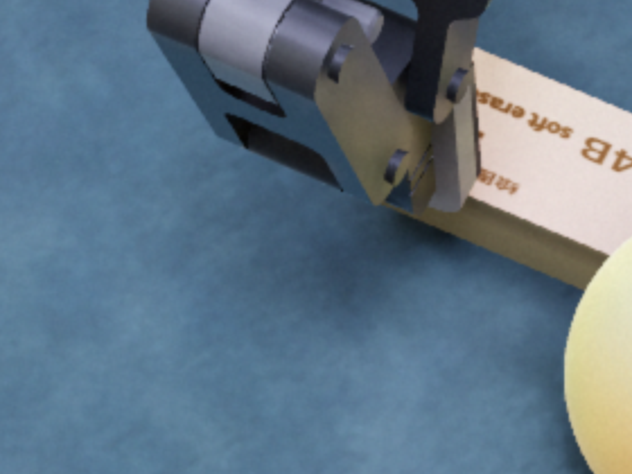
measured depth of pixel [123, 188] = 0.74 m
measured distance pixel [253, 102] to pixel [470, 244] = 0.11 m
lens-to-pixel [470, 244] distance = 0.73 m
pixel [260, 7] distance to camera = 0.61 m
point-to-point distance pixel [32, 262]–pixel [260, 7] = 0.14 m
pixel [1, 432]–pixel [123, 188] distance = 0.04 m
